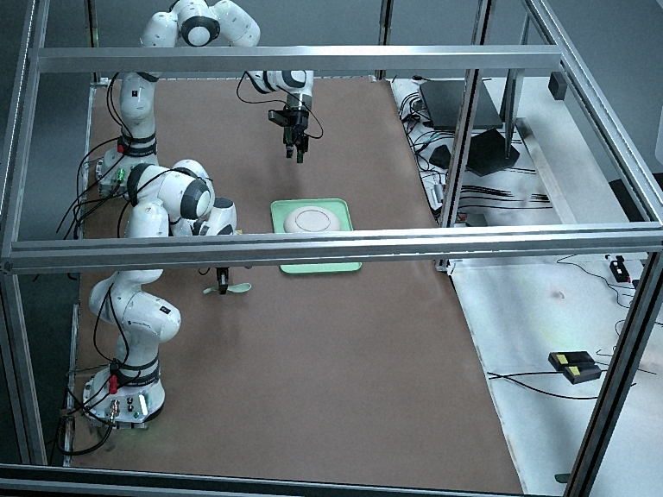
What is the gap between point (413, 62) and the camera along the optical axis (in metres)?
2.32

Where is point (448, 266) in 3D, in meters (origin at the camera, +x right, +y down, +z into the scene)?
(0.393, 0.059, 3.582)

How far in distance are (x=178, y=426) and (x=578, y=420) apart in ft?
3.79

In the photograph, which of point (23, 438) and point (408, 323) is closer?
point (23, 438)

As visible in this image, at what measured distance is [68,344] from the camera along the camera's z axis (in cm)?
417.9

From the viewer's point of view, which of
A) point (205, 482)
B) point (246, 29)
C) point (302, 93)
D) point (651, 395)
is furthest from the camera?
point (302, 93)

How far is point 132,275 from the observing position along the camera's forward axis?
8.800ft

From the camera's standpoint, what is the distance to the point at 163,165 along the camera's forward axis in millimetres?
3870

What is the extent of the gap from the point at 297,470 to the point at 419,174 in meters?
1.45

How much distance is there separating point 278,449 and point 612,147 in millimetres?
1315

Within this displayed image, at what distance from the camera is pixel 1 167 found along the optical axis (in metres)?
1.90

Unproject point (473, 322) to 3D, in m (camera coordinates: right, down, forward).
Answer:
(0.451, 0.234, 3.385)

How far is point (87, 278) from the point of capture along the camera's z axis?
339.0 cm

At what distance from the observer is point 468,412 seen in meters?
3.08

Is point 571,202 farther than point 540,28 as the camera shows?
Yes

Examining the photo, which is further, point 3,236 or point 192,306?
point 192,306

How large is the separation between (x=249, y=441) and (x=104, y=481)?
1.55 meters

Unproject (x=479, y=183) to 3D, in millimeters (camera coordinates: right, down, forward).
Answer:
(548, -241, 3948)

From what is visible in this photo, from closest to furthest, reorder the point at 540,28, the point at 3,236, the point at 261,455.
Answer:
the point at 3,236 → the point at 540,28 → the point at 261,455

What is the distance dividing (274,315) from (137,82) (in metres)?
0.90

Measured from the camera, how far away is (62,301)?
4357 millimetres

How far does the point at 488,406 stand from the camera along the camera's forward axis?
3097 mm

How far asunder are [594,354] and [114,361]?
146.7 centimetres
